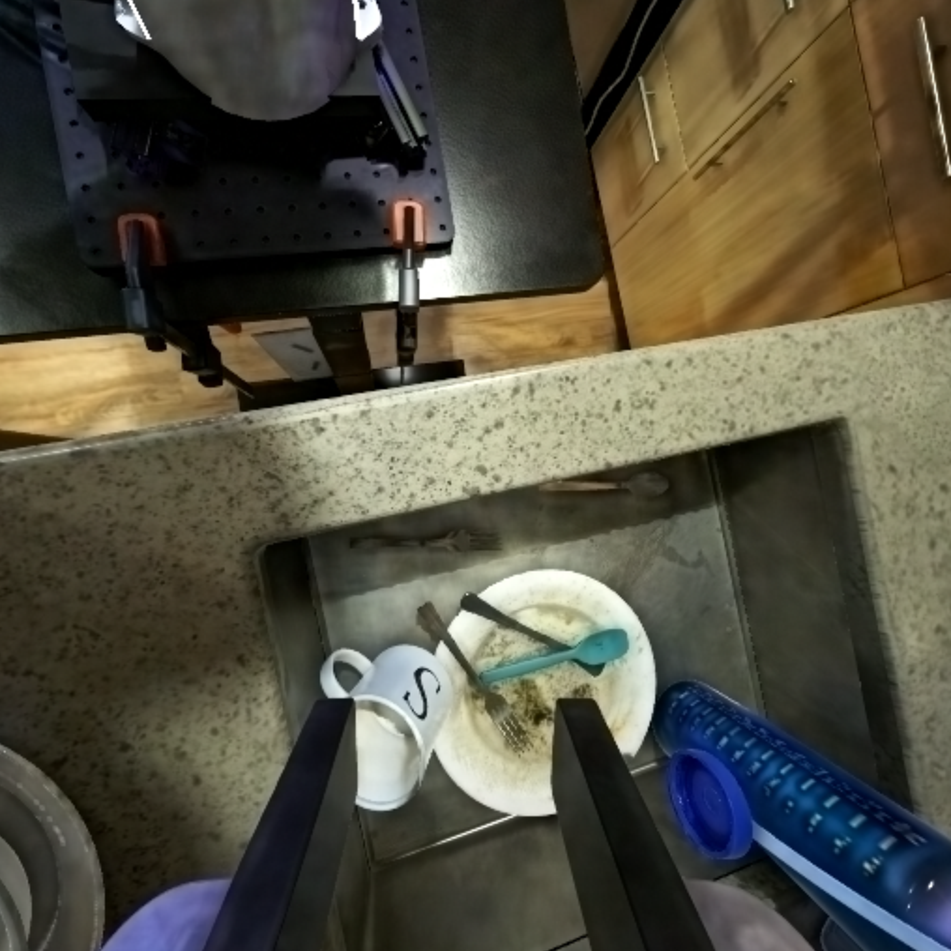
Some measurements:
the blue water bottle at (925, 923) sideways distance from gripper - right: 290 millimeters
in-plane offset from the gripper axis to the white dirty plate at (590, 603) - right: 165 millimeters / down: 173 millimeters
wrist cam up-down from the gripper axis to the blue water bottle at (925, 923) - down: 251 millimeters
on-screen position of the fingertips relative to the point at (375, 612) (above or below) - below
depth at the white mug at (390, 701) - 319 millimeters
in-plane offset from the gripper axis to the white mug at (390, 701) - left: 50 millimeters / down: 183 millimeters
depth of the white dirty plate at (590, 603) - 450 millimeters
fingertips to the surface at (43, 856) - left: 251 millimeters / down: 214 millimeters / forward: 127 millimeters
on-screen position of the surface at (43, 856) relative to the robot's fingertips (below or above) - below
